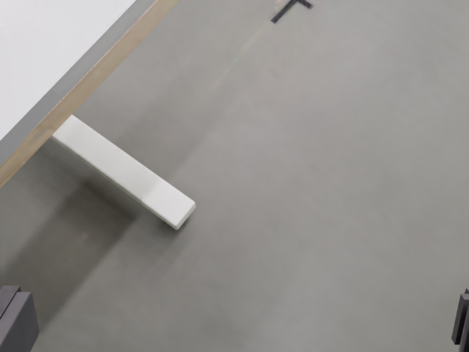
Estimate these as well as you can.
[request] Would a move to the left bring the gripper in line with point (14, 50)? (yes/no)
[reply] yes
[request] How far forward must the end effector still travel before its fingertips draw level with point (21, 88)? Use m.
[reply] Estimated 0.287 meters.
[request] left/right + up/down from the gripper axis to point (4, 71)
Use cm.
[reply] It's 17.3 centimeters left and 1.6 centimeters down.
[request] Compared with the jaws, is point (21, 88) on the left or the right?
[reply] Easy: left.
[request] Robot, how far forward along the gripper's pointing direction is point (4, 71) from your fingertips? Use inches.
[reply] Approx. 11.7 inches.
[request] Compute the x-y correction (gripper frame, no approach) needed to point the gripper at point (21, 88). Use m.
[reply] It's 0.158 meters left and 0.026 meters down.
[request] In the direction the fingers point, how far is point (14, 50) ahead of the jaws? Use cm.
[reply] Something like 31.0 centimeters.
